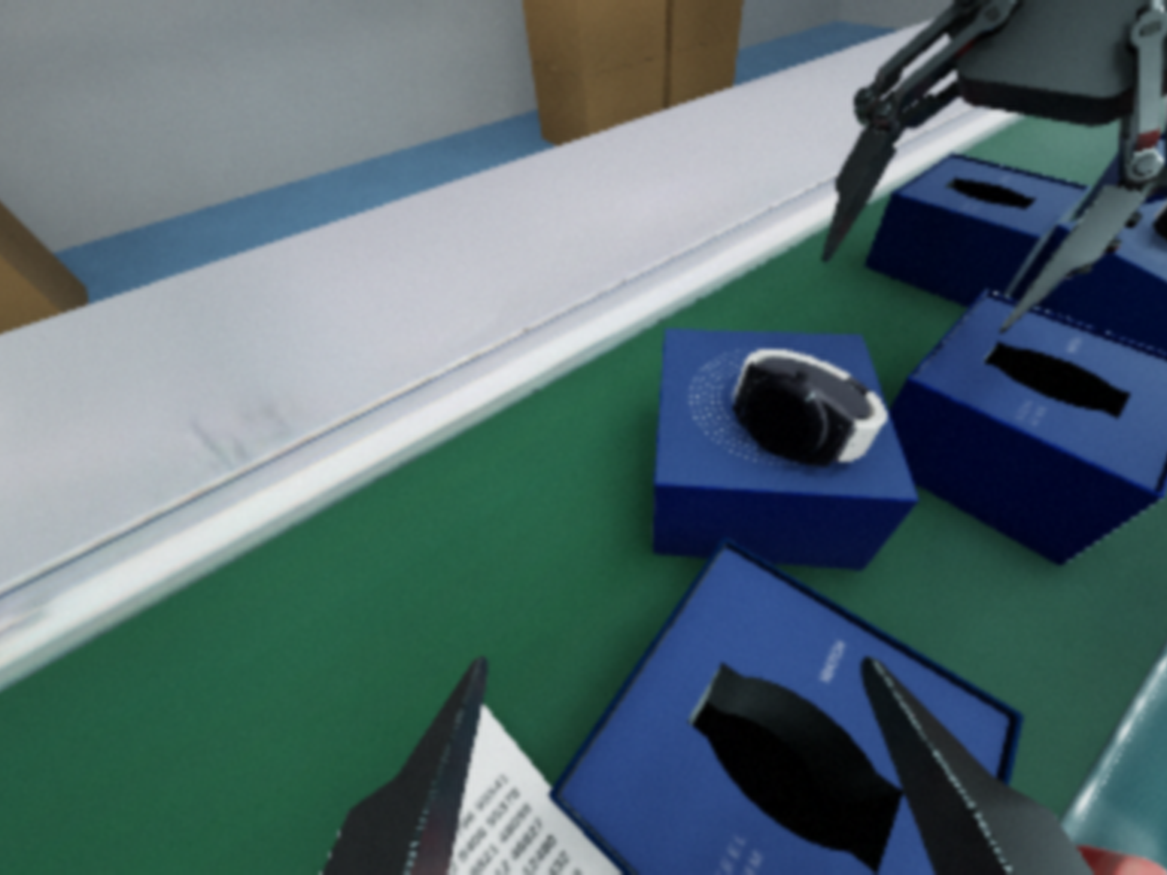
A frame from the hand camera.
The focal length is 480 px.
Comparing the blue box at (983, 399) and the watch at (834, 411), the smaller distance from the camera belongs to the watch.
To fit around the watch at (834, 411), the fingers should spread 7.0 centimeters.
